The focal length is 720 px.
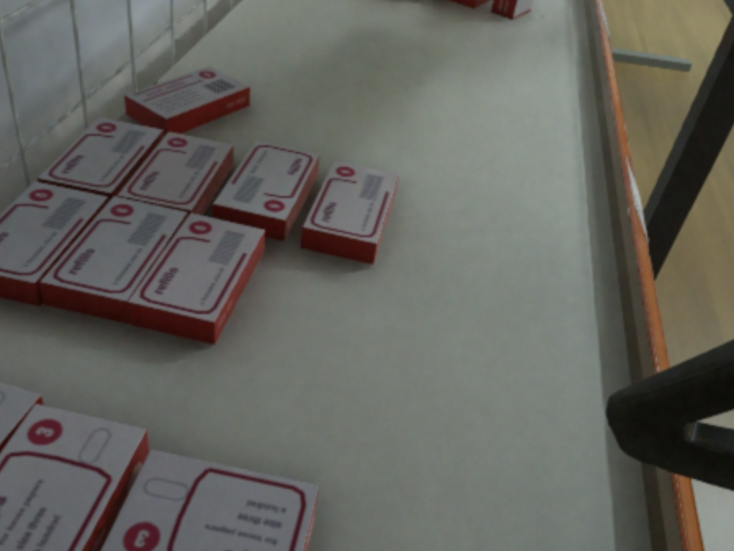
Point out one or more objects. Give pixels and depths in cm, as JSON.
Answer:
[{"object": "staple box", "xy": [201, 265], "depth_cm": 30.9}]

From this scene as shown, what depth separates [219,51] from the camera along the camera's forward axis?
0.508 m

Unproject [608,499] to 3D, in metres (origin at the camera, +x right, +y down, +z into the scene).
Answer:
(0.088, 0.081, 0.260)

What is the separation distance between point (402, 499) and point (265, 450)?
0.169 feet

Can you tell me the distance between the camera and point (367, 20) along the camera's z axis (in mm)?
591

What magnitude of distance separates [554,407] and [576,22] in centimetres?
47.9

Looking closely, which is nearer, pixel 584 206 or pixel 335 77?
pixel 584 206

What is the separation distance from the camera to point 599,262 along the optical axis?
1.218 ft

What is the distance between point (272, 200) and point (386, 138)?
11.8 centimetres

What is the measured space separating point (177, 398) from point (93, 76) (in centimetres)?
31.7

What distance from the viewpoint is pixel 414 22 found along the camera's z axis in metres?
0.602

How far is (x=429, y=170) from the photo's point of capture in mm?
420

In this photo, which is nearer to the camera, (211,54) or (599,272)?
(599,272)

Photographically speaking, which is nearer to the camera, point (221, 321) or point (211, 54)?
point (221, 321)

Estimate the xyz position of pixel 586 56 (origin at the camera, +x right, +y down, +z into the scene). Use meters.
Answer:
(0.182, -0.182, 0.593)

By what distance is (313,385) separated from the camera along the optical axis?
0.283 meters

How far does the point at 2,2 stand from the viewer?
0.387 m

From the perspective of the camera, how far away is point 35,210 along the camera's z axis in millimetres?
324
